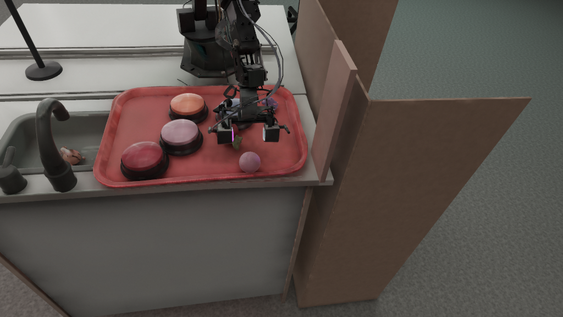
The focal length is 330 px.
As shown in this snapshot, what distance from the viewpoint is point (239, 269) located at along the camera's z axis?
957 mm

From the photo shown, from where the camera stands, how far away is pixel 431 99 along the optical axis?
541 millimetres

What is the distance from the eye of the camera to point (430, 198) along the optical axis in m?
0.765

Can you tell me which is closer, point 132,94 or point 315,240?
point 132,94

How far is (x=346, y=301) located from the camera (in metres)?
1.212

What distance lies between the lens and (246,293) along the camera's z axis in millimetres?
1093

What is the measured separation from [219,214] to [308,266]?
40.0 cm

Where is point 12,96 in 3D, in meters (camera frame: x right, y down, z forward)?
(-0.623, -0.144, 0.763)

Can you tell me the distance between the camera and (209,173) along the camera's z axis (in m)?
0.645

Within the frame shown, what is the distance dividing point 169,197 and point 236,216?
16.0 cm

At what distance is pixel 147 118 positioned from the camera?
0.740m

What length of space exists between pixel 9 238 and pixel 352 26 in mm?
1031

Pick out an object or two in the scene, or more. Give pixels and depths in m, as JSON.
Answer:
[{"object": "pink ball", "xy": [252, 164], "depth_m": 0.627}, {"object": "red button", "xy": [148, 167], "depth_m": 0.603}, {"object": "pink button", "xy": [174, 142], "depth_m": 0.648}, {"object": "tap knob", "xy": [10, 180], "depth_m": 0.565}, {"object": "orange button", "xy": [197, 111], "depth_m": 0.725}]

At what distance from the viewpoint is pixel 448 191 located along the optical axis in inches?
29.65

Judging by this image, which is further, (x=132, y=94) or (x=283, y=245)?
(x=283, y=245)

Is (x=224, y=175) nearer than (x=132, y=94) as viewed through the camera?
Yes

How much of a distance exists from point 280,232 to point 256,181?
9.44 inches

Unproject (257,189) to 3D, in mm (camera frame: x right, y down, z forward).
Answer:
(-51, 64, 691)
